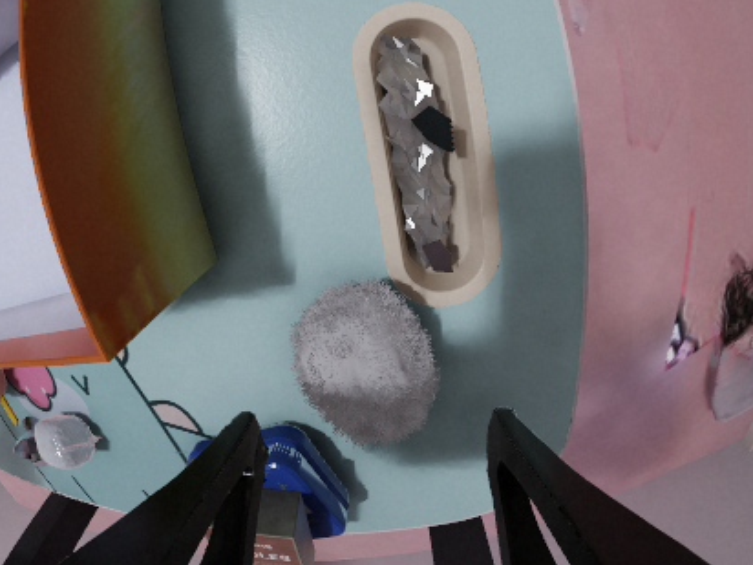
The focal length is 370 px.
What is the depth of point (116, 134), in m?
0.076
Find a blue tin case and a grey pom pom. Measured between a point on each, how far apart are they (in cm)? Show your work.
Blue tin case: pixel (275, 437), depth ≈ 13.6 cm
Grey pom pom: pixel (388, 397), depth ≈ 9.9 cm
Difference in the image plane ≈ 5.8 cm
Depth difference = 13.6 − 9.9 = 3.7 cm
Distance = √(difference in the image plane² + depth difference²) = √(5.8² + 3.7²) = 6.9 cm
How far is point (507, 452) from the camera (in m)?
0.074
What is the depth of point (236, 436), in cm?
7.5
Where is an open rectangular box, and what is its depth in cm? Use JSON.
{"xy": [39, 114], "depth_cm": 4.9}
